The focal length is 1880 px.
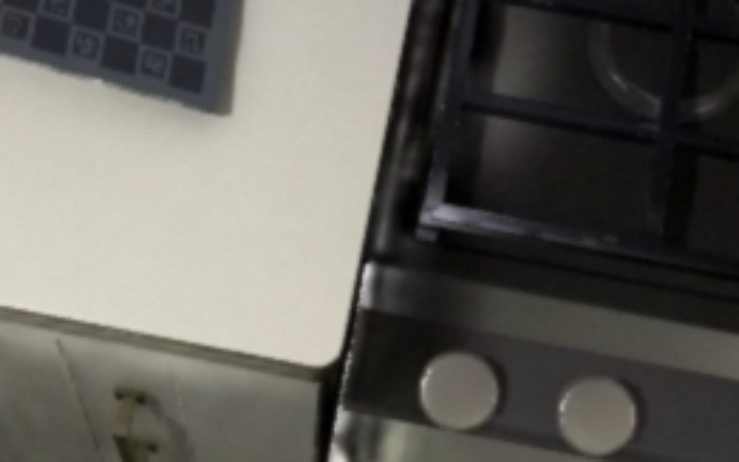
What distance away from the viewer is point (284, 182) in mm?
1015

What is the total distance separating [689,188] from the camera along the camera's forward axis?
3.366 feet

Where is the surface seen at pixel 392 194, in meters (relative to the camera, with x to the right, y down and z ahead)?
(0.012, -0.020, 1.009)

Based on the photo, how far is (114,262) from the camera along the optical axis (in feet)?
3.264

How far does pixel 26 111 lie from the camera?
1.022 m

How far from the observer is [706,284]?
1.008m

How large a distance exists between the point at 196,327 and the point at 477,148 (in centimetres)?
18.2

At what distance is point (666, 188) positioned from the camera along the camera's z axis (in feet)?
3.242

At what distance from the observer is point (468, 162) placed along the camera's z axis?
1.025 metres

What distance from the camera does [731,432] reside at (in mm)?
981

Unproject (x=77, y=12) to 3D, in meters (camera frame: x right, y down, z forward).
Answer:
(-0.154, -0.115, 0.997)

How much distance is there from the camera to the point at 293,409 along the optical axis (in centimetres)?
116.6

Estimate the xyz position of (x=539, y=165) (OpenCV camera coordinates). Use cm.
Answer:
(9.2, -3.5, 102.7)

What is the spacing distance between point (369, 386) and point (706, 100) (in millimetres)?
244

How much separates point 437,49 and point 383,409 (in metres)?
0.205
